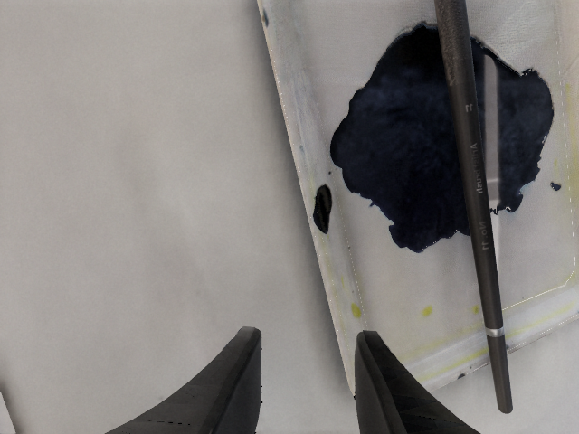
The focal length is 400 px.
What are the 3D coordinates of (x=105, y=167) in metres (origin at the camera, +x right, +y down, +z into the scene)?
(-0.076, -0.020, 0.166)

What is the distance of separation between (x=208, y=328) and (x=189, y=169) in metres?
0.075

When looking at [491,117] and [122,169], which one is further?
[491,117]

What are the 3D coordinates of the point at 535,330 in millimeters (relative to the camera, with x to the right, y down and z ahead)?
(150, 69, 247)

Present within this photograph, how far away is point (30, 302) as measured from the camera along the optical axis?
0.537ft

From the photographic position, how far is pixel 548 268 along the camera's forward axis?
0.837 feet

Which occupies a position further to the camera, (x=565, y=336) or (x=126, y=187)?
(x=565, y=336)

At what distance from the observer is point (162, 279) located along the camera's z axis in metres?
0.180

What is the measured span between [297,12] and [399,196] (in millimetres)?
102

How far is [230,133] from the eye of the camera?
0.181 metres

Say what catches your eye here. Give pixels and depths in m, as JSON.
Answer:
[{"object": "dark paint brush", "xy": [471, 172], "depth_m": 0.202}]

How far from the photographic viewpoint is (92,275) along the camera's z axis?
0.170m

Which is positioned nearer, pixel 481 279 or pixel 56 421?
pixel 56 421

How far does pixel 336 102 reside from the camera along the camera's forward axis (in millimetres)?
193

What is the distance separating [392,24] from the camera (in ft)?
0.645

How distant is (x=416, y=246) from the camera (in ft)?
0.717

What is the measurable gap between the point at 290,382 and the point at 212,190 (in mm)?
107

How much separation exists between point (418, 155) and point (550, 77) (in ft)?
0.329
